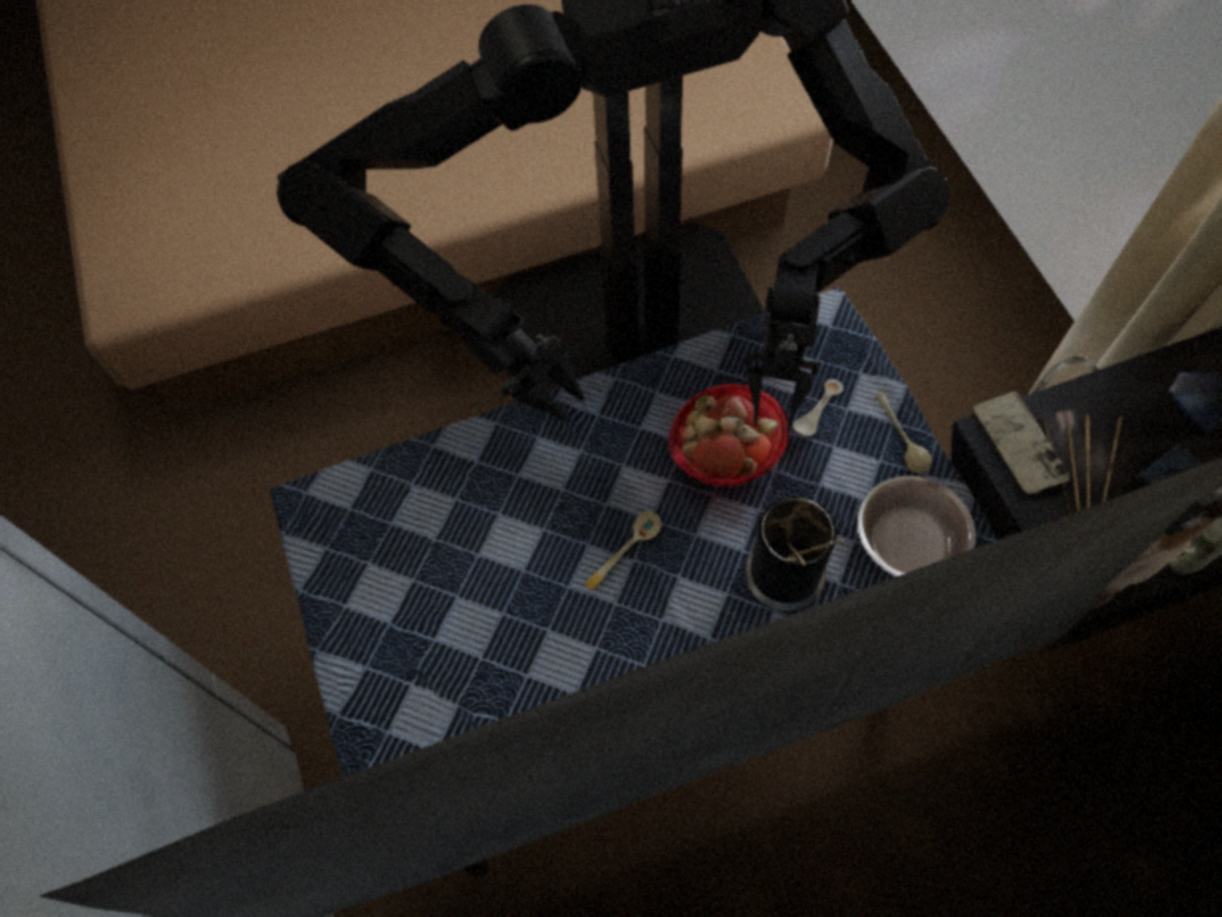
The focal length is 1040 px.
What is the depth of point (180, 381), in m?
2.545
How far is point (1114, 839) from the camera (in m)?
2.104
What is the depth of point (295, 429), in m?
2.619
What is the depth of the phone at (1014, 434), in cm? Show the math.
True size ≈ 16.8 cm
Opposite edges: (992, 398), (1049, 488)
Size in the image = √((1049 - 992)² + (488 - 398)²) = 107 px
Distance from the camera = focal length · true size / size in the image = 1040 · 16.8 / 107 = 163.3 cm
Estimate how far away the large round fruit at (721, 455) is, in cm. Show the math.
True size ≈ 7.8 cm
Opposite edges: (693, 455), (744, 455)
Size in the image = 744 - 693 = 51 px
Distance from the camera = focal length · true size / size in the image = 1040 · 7.8 / 51 = 159.1 cm
